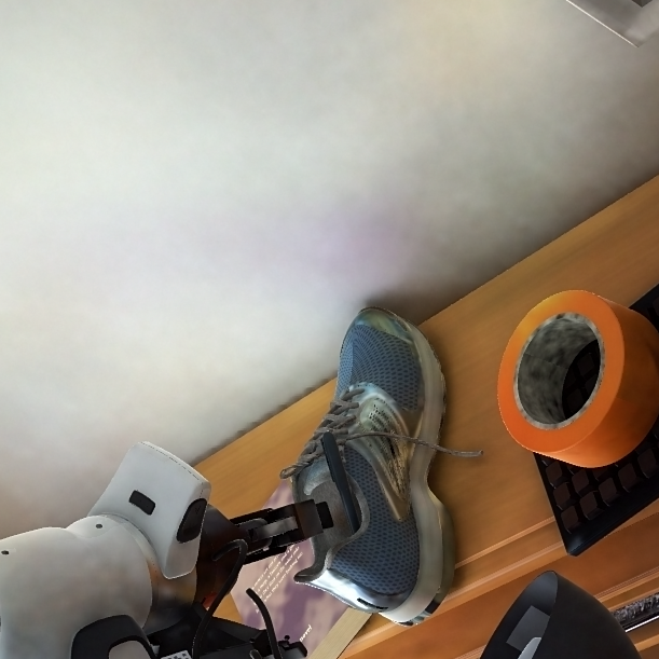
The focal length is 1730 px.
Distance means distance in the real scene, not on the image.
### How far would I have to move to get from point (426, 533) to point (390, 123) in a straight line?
The direct distance between point (426, 533) and point (390, 123) works out to 0.32 m.

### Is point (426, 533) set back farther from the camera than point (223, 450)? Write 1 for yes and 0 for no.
0

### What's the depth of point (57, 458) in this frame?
Looking through the camera, point (57, 458) is about 1.67 m away.

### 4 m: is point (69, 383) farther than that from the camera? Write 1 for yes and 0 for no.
0

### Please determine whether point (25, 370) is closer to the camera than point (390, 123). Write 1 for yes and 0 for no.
0

